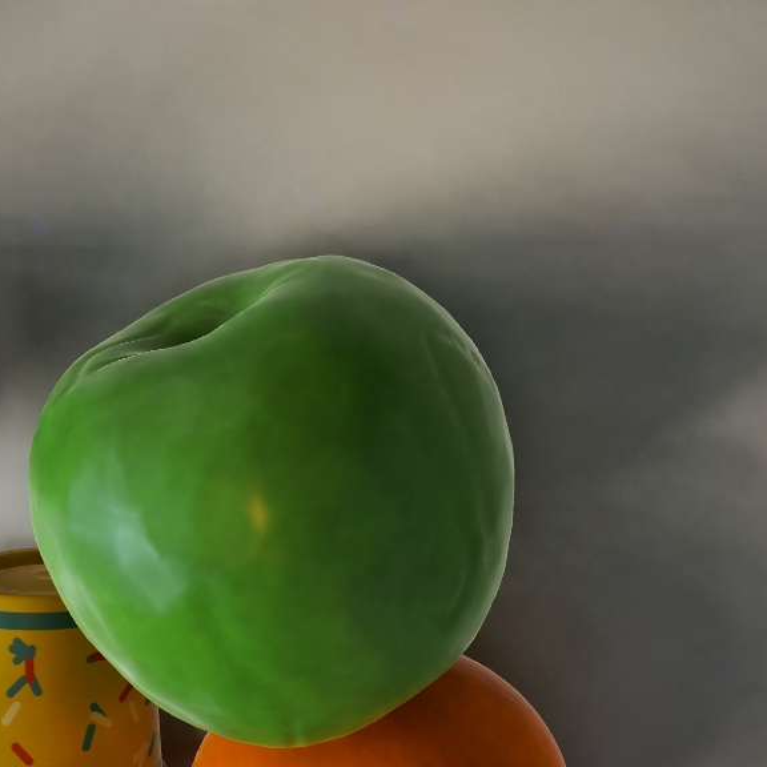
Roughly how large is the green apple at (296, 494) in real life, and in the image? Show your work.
Actual span ≈ 7.2 cm
Edge pixels: (81, 629), (491, 373)
Span in pixels = √((491 - 81)² + (629 - 373)²) = 483 px
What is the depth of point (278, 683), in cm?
14.9
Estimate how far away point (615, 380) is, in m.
0.215
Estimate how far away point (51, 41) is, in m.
0.200
